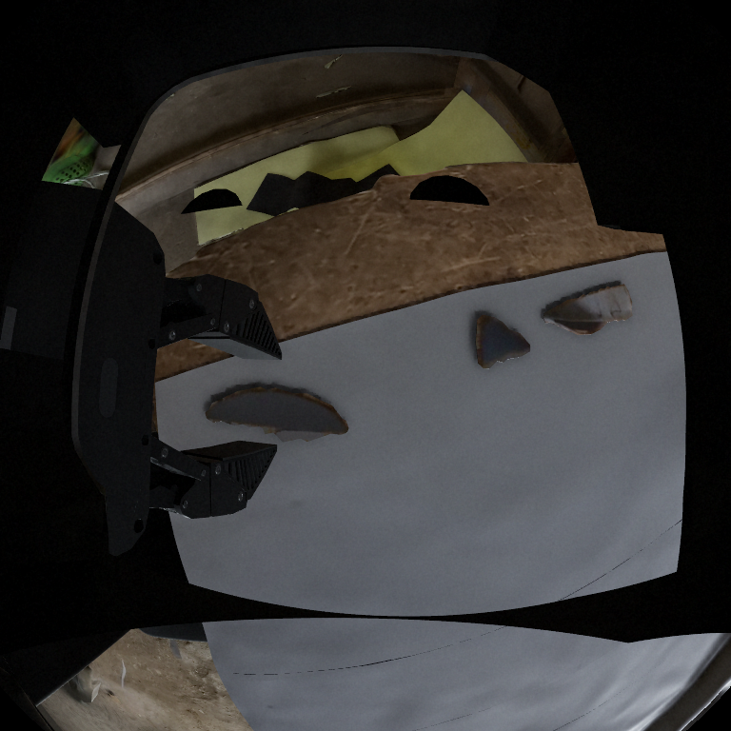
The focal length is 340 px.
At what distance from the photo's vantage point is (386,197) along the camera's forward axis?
0.27m

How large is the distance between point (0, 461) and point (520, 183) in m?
0.37

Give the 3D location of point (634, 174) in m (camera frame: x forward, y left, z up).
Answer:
(0.015, -0.018, 0.013)

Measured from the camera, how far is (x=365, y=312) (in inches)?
10.25

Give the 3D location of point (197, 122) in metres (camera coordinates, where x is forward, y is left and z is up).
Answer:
(1.138, 0.785, 1.136)

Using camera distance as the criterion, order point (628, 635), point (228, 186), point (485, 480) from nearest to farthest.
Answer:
point (628, 635)
point (485, 480)
point (228, 186)

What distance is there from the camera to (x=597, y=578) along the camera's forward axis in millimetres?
222

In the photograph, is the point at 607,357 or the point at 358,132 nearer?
the point at 607,357

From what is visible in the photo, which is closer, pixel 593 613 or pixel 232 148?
pixel 593 613

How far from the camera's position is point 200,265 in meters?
0.27

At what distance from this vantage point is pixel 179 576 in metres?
0.56

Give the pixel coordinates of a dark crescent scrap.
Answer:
(288, 408)

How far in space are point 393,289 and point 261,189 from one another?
1.06 m

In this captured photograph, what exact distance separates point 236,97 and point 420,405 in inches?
67.66

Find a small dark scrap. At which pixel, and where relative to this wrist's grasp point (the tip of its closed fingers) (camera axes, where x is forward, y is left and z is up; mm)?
(489, 332), offset (44, -164, 49)

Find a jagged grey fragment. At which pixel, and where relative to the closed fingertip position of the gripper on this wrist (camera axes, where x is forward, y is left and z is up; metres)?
[593,305], offset (0.046, -0.273, 0.078)

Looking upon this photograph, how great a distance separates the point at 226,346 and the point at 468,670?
0.34 metres

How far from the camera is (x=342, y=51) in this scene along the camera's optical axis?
0.94 inches

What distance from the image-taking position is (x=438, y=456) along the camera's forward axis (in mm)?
241

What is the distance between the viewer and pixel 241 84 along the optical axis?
3.831 ft
